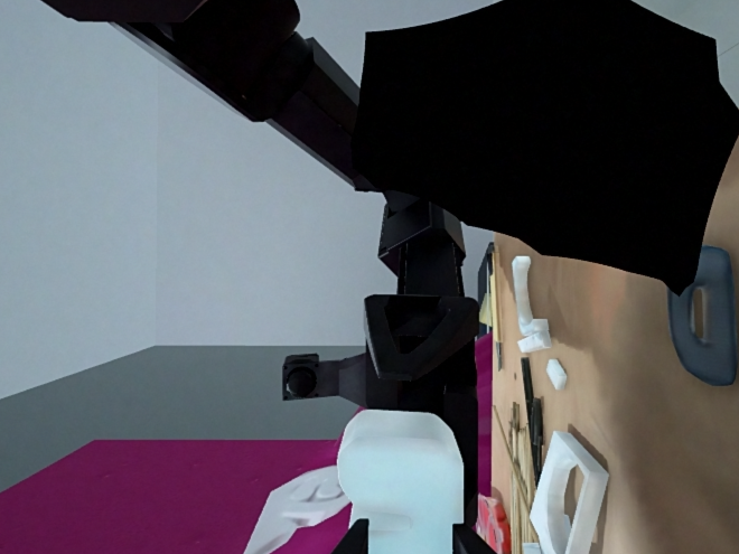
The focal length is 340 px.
Q: sideways move needed to align with the black rod located at 526,374 in millimeters?
A: Taken left-right from the claw, the black rod located at 526,374 is located 141 millimeters right.
Q: With 500 millimeters more along my pointing direction, would I still be short of the black rod located at 526,374? Answer yes or no.
A: No
